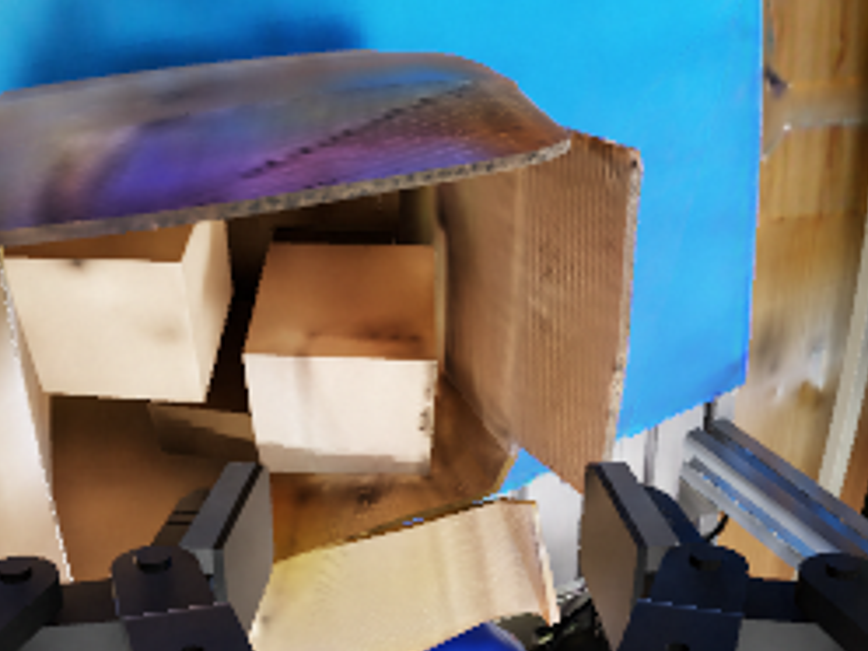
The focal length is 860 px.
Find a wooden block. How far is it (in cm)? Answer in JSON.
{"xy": [362, 386], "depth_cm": 21.9}
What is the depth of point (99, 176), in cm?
14.5
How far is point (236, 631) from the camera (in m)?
0.084
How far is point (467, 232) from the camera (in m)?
0.240
